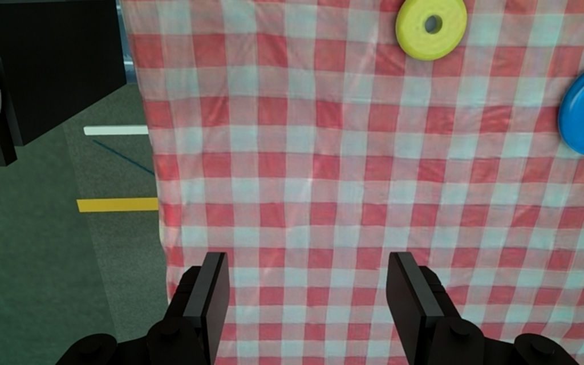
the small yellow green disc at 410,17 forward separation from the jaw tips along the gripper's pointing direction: 28.4 cm
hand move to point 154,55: 14.1 cm to the left, 5.4 cm up, 29.3 cm forward
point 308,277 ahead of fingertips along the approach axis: 31.2 cm
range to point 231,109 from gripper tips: 30.6 cm
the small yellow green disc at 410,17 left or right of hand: right
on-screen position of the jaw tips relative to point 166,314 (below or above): above
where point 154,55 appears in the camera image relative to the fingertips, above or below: above
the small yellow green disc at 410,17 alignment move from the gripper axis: 10.4 cm to the right, 8.8 cm up
